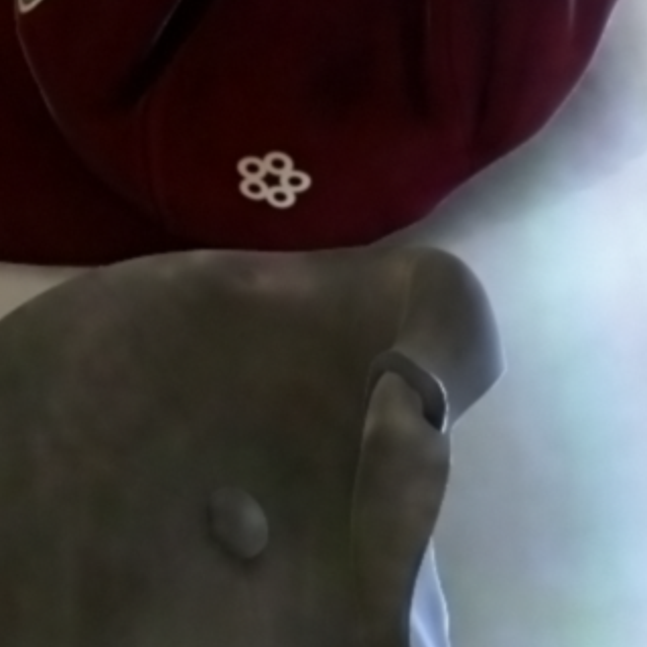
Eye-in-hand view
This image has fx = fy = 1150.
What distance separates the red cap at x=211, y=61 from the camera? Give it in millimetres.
376 millimetres
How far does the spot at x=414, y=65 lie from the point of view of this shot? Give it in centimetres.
38.7 centimetres
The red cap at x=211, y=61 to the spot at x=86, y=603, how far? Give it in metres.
0.224 metres
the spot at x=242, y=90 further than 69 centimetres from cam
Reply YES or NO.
NO
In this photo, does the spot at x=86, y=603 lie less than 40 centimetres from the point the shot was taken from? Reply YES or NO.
YES
